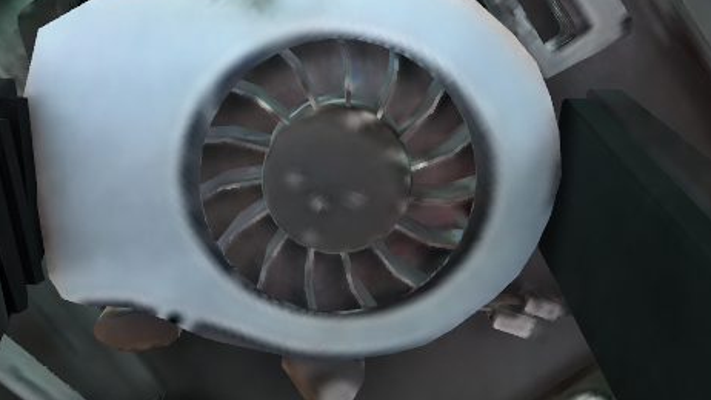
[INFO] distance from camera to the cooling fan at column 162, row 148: 3 inches
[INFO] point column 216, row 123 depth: 4 inches
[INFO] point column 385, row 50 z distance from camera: 4 inches
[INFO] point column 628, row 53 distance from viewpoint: 4 inches
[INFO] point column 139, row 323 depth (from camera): 4 inches
